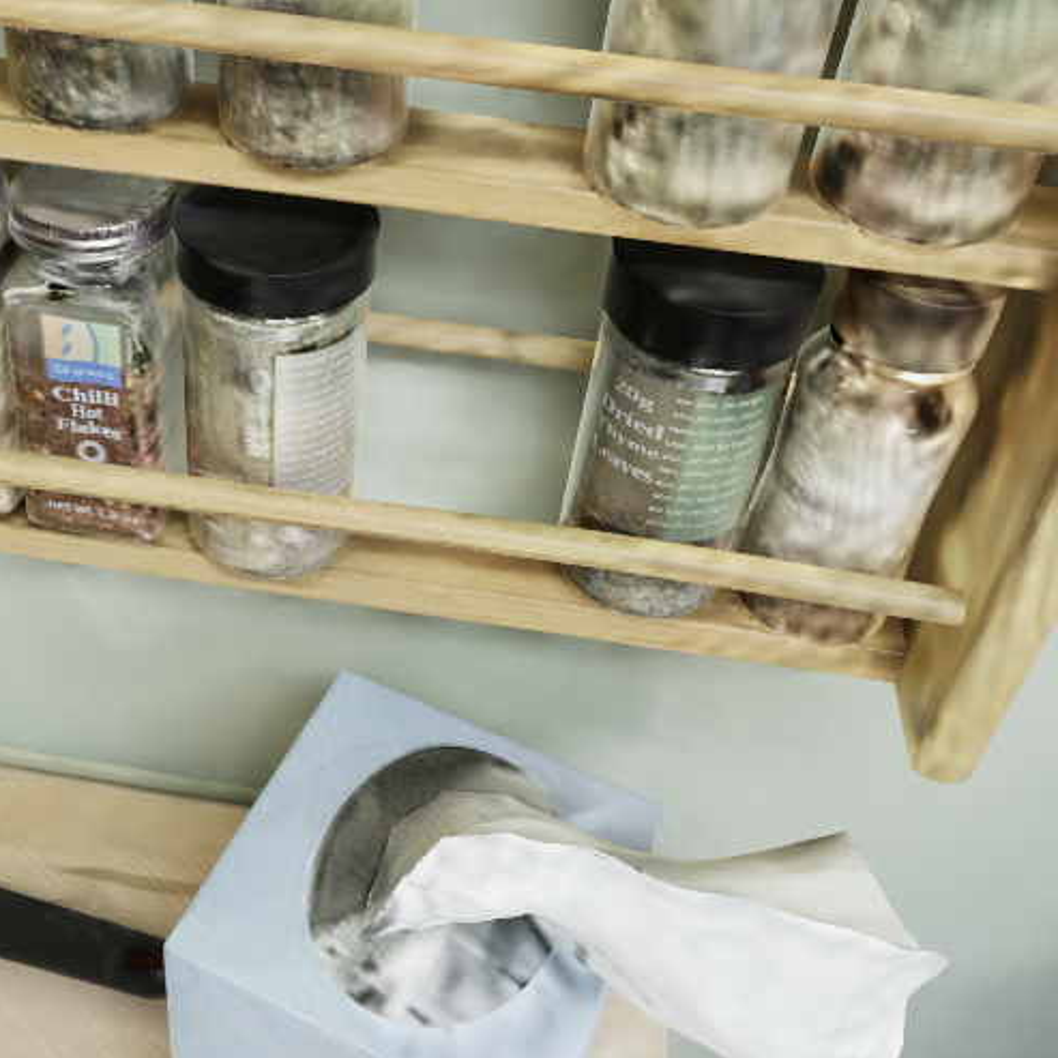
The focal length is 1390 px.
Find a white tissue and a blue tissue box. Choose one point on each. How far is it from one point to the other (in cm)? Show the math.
White tissue: at (812, 996), depth ≈ 31.1 cm
Blue tissue box: at (438, 998), depth ≈ 36.7 cm
Difference across the image ≈ 8.5 cm
Depth difference = 36.7 - 31.1 = 5.6 cm
Distance = sqrt(difference across the image^2 + depth difference^2) = sqrt(8.5^2 + 5.6^2) = 10.2 cm
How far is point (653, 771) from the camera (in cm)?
53.2
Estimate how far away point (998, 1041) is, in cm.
61.0
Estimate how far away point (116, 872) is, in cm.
54.1
